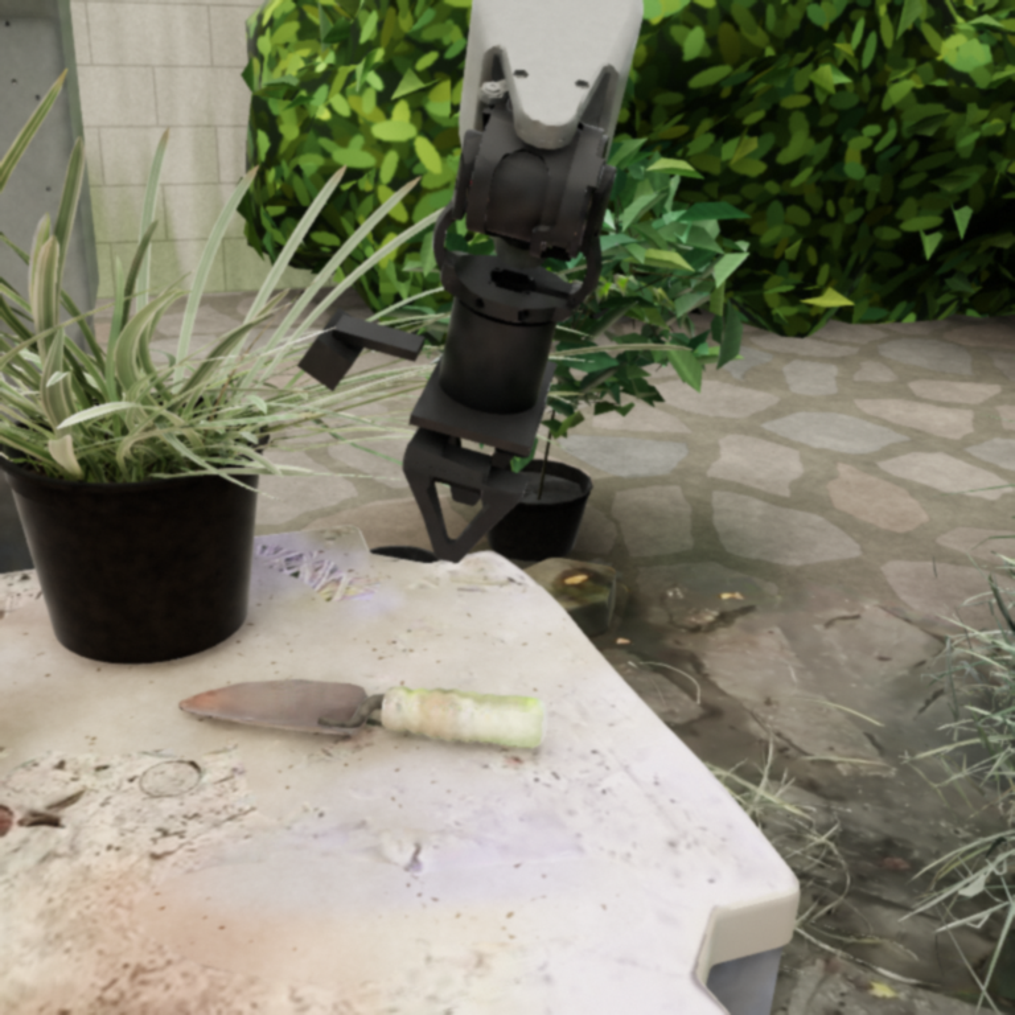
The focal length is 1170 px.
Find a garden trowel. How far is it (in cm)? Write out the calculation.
Location: (509, 720)
Endpoints: (193, 696), (547, 722)
Apparent size = √((547 - 193)² + (722 - 696)²) = 355 px
Actual size ≈ 26.2 cm
Distance from the camera = focal length × actual size / apparent size = 1170 × 26.2 / 355 = 86.3 cm
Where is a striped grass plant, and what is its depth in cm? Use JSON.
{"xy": [111, 456], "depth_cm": 82.3}
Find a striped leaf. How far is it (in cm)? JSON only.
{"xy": [398, 194], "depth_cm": 99.7}
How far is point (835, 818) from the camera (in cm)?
181.2
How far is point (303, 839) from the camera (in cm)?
71.7
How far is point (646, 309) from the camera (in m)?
2.038
